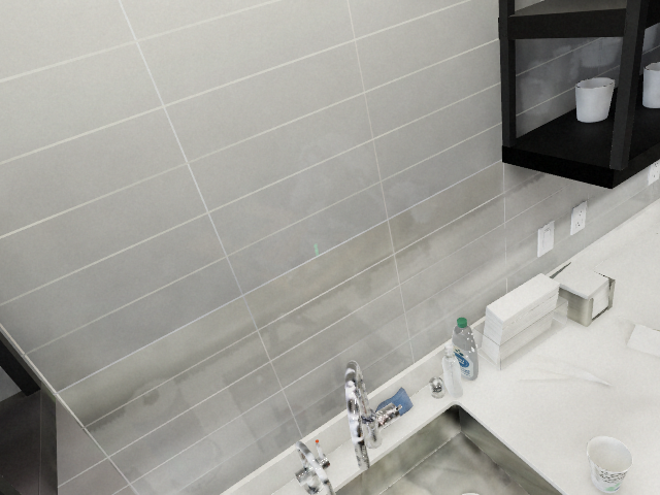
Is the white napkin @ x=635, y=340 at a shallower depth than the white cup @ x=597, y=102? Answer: No
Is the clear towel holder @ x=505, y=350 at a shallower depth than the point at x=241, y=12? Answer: No
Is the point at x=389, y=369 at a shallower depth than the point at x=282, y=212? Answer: No
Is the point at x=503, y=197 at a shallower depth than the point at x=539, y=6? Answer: No
